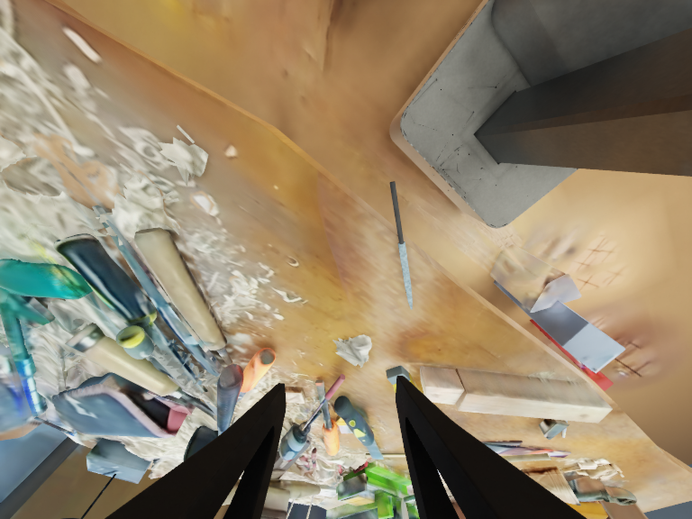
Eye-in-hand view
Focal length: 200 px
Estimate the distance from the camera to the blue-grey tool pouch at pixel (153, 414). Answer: 28.4 cm
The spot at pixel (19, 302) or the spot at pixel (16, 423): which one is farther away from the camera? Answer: The spot at pixel (16, 423)
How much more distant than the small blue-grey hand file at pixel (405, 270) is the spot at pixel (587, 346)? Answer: 50.7 cm
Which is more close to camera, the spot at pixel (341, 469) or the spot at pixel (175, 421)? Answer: The spot at pixel (175, 421)
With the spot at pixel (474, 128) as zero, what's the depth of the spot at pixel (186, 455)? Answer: -22.6 cm
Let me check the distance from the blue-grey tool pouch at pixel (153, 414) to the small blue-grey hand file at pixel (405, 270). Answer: 40.2 cm
